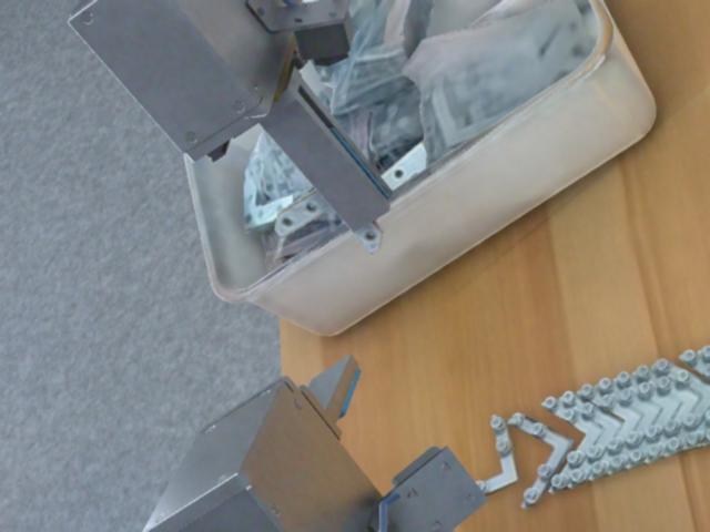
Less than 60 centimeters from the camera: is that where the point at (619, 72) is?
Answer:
no
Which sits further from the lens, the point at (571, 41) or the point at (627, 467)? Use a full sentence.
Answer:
Between the point at (627, 467) and the point at (571, 41), the more distant from the lens is the point at (571, 41).
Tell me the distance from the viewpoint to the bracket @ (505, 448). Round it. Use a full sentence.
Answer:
The depth at the bracket @ (505, 448) is 81 centimeters.
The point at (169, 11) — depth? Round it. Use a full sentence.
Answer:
The estimated depth of the point at (169, 11) from the camera is 65 centimeters.
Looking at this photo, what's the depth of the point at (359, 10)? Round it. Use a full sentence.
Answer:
The distance between the camera and the point at (359, 10) comes out to 93 centimeters.
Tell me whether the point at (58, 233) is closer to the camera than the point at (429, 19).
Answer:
no
